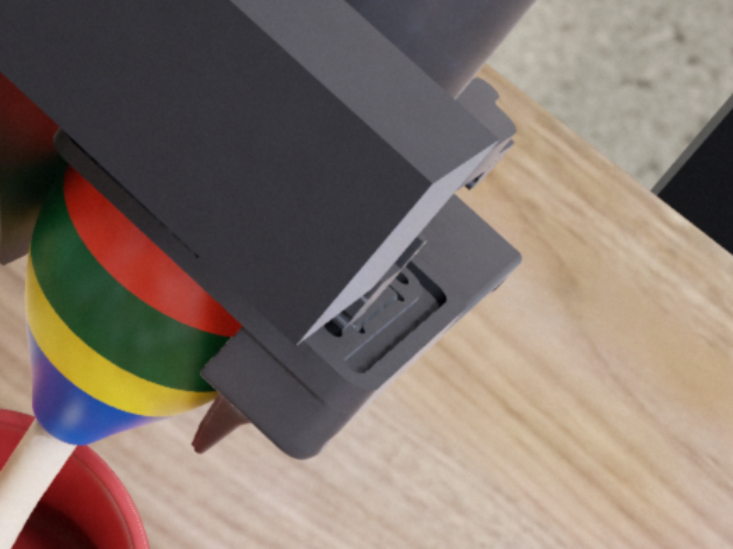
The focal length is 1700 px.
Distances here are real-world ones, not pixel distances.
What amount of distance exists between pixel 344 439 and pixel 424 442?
2.4cm

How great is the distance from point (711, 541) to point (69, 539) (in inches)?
7.58

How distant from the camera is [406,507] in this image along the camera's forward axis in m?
0.51

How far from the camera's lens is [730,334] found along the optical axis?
0.54m

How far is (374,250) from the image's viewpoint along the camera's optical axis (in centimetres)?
18.2

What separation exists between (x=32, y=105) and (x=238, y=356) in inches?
3.50

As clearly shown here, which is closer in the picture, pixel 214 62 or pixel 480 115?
pixel 214 62

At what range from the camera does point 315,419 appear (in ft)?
0.80

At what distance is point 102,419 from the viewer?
0.35m

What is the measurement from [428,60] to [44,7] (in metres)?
0.09

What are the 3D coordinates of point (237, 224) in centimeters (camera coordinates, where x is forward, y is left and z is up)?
(18.7, 1.4, 0.6)

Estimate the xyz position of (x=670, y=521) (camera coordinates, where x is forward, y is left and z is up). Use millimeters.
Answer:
(517, -92, -75)

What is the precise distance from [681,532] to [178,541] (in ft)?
0.50

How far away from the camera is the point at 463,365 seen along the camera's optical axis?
1.716 ft

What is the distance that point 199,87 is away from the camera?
18.4cm

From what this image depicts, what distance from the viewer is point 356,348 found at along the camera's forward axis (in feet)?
0.82

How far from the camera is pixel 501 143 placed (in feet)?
0.98

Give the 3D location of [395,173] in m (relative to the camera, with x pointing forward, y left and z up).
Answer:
(0.179, -0.003, 0.011)

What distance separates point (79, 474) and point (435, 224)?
152 millimetres
